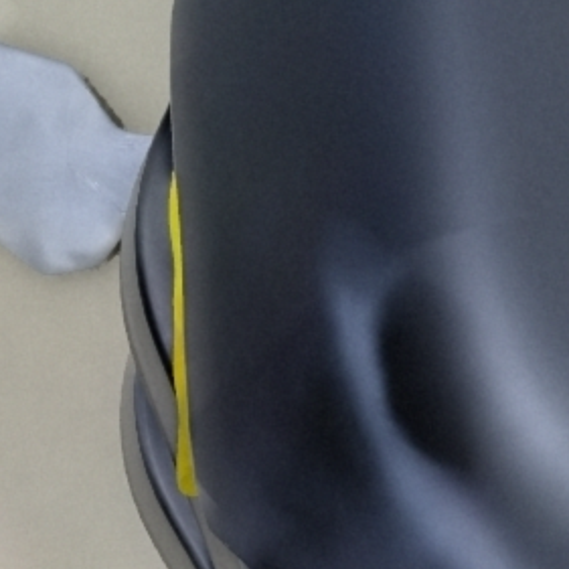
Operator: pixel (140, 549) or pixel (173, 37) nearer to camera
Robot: pixel (173, 37)
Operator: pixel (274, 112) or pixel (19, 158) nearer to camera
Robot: pixel (274, 112)
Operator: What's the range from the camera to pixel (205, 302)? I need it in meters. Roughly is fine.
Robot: Looks like 0.58 meters.
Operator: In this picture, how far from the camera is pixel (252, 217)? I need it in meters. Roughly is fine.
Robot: 0.56 meters from the camera.
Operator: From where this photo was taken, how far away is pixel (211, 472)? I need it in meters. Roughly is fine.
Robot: About 0.57 meters.
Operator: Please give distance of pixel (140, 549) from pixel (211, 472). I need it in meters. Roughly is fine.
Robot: approx 0.19 meters
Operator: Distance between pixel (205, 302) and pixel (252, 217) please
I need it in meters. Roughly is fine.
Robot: ~0.03 meters
